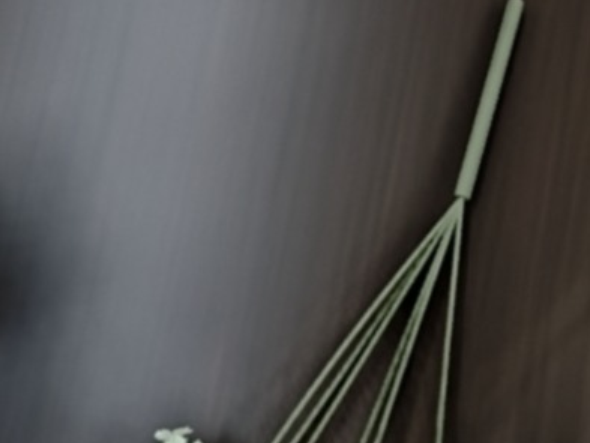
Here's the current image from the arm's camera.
<question>Looking at this photo, what's the depth of the spot at pixel 304,164?</question>
<answer>Around 25.1 cm.</answer>
<question>How far away does the spot at pixel 499,93 sit from the point where this was shot?</question>
<answer>Roughly 25.0 cm from the viewpoint.</answer>
<question>depth from camera for the spot at pixel 586,365</question>
<answer>23.6 cm.</answer>
<question>I'd like the distance from the camera to the spot at pixel 322,90.</question>
<answer>Depth: 25.4 cm.</answer>
